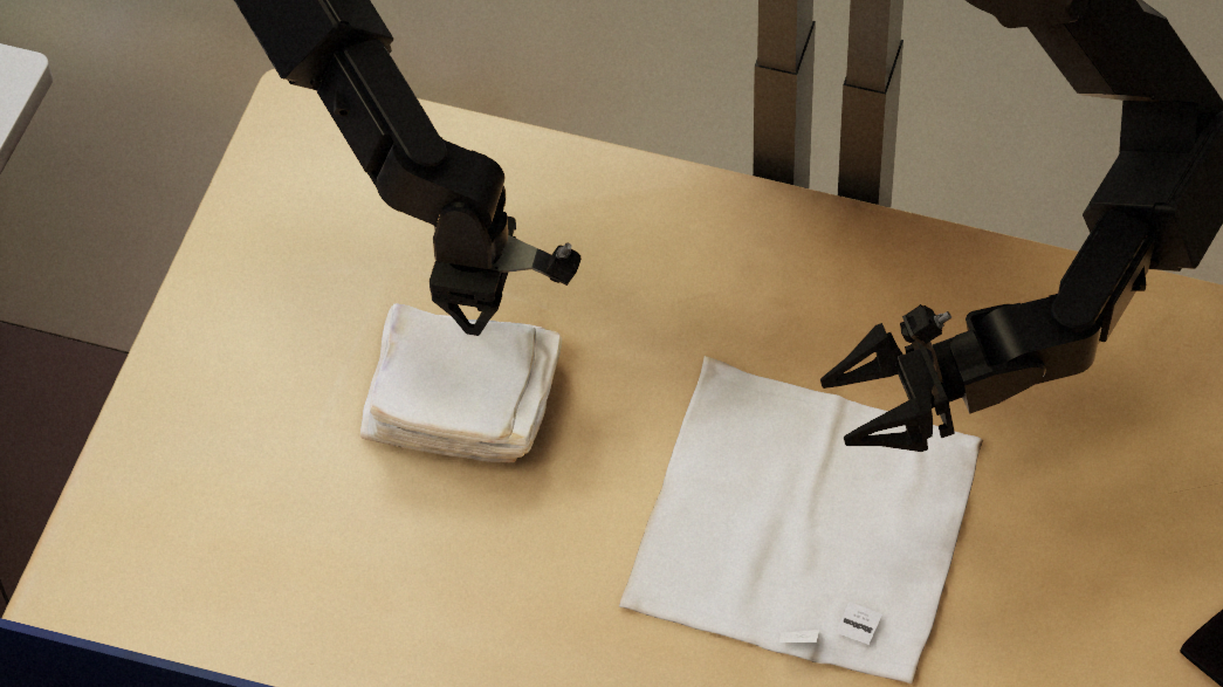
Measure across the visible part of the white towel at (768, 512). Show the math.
Real size ≈ 29.9 cm
Endpoints: (663, 482), (950, 566)
Apparent size = √((950 − 663)² + (566 − 482)²) = 299 px
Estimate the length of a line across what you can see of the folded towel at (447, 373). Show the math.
Real size ≈ 14.4 cm
Endpoints: (382, 363), (526, 387)
Apparent size = √((526 − 382)² + (387 − 363)²) = 146 px
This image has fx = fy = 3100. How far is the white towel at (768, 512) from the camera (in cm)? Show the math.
Depth = focal length × real size ÷ apparent size = 3100 × 29.9 ÷ 299 = 310.0 cm
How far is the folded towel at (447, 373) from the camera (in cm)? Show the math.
Depth = focal length × real size ÷ apparent size = 3100 × 14.4 ÷ 146 = 305.8 cm
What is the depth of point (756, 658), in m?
2.987
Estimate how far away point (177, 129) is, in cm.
427.4
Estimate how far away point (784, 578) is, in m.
3.033
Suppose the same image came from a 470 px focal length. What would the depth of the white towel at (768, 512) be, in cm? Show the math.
Depth = focal length × real size ÷ apparent size = 470 × 29.9 ÷ 299 = 47.0 cm
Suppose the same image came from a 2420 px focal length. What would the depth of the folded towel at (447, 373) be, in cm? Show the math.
Depth = focal length × real size ÷ apparent size = 2420 × 14.4 ÷ 146 = 238.7 cm
